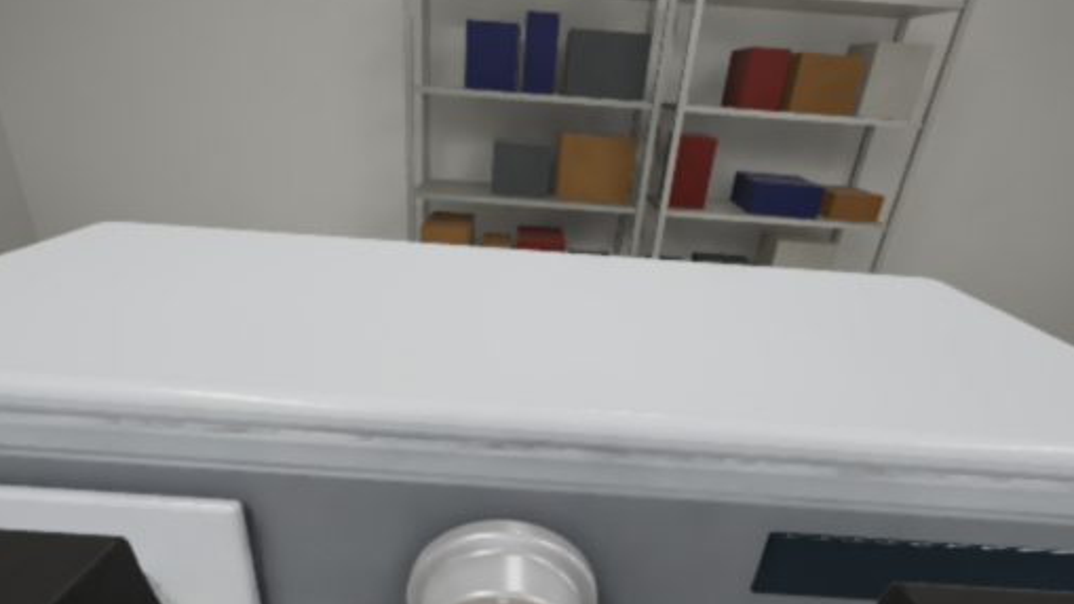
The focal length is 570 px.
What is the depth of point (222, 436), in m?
0.136
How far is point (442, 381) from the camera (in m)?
0.140
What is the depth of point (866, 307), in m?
0.213
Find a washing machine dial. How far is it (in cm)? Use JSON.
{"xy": [469, 573], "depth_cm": 13.3}
